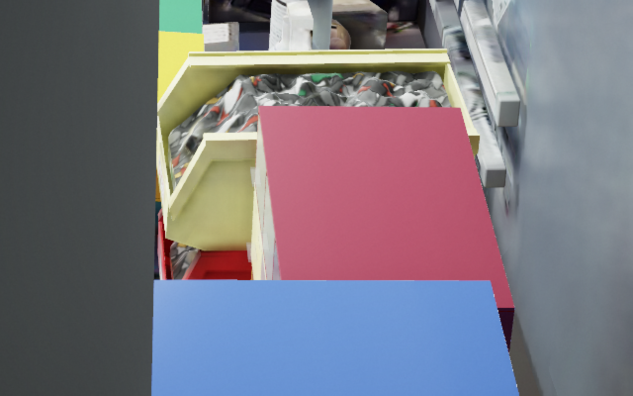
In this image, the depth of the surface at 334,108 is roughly 1.63m.
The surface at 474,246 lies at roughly 1.50m from the camera.
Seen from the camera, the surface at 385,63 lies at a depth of 1.78m.
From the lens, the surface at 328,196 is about 1.54m away.
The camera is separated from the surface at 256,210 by 1.64m.
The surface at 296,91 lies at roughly 1.75m from the camera.
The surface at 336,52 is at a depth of 1.79m.
